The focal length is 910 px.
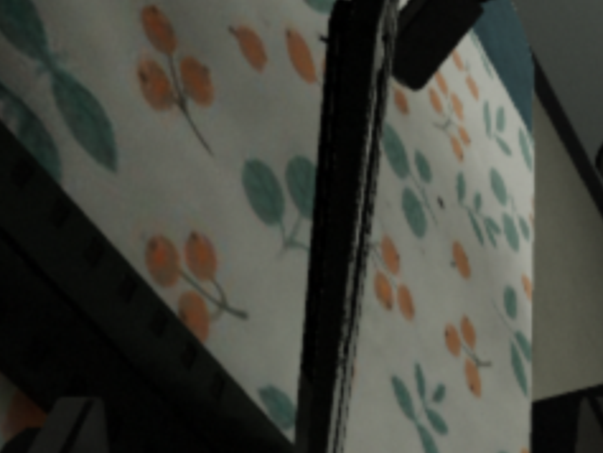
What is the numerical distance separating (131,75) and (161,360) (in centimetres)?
11.3

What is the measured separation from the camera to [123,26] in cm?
35.3

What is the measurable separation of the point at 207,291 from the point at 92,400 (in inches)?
7.23

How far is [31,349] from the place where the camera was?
0.26 metres

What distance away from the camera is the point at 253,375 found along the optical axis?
1.149 ft

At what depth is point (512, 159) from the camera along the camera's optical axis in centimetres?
77.3

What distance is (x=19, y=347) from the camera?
0.830 feet

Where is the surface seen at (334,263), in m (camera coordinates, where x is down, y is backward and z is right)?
(0.008, -0.200, 0.007)

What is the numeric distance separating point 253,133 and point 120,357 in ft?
0.50

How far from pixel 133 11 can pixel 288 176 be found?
0.11 meters

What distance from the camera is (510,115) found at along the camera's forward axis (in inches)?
32.07

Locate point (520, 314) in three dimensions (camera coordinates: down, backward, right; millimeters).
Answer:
(63, -651, 159)

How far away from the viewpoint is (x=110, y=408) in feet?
0.90

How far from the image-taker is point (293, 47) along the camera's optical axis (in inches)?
18.75

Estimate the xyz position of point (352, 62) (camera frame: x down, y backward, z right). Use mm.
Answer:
(-31, -168, 10)

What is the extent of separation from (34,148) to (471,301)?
0.35 metres

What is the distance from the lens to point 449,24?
297 mm
